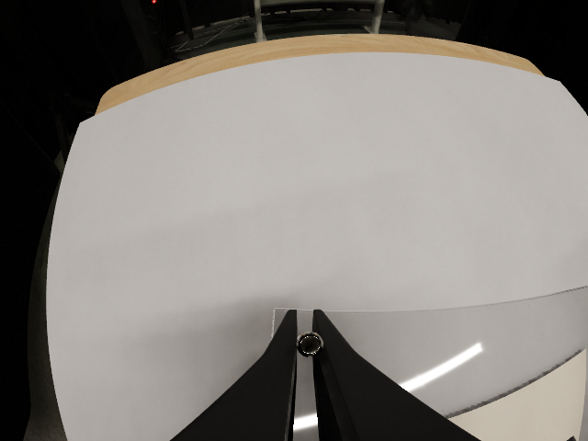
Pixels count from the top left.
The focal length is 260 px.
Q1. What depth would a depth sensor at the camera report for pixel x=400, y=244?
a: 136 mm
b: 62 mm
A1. a: 136 mm

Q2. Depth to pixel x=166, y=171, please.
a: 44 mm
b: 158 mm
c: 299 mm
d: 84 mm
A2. b: 158 mm

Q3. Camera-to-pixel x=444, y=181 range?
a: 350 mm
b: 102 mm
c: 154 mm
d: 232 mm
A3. c: 154 mm

